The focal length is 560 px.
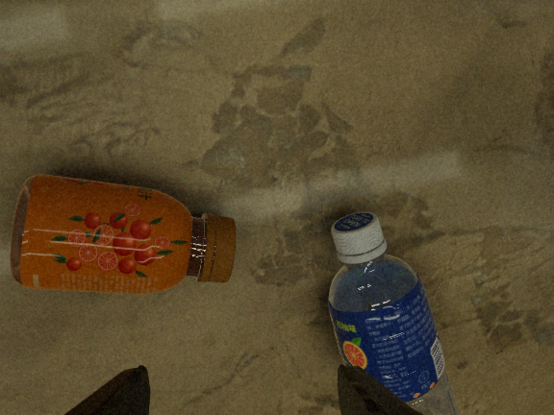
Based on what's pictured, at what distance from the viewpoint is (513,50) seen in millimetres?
360

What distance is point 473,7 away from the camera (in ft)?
1.14

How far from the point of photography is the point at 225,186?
0.35 meters

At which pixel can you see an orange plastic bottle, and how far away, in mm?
[88,225], 287 mm

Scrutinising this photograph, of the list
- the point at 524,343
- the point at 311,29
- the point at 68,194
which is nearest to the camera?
the point at 68,194

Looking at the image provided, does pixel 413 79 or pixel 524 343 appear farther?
pixel 524 343

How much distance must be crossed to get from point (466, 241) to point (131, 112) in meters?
0.24

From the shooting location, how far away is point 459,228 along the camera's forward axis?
1.283ft

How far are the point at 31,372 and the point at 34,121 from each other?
0.17 m

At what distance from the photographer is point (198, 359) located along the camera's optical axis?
387 millimetres

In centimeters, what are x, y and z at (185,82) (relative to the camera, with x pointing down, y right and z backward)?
(-7.5, -5.5, -33.2)

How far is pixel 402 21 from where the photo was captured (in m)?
0.34

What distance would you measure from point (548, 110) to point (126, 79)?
0.28 meters

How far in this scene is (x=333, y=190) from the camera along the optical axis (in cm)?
36.7

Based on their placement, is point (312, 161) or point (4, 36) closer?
point (4, 36)

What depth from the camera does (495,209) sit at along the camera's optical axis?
392mm

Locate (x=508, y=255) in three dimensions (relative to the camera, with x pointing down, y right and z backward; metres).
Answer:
(0.034, 0.166, -0.404)

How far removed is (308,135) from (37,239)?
17.1 centimetres
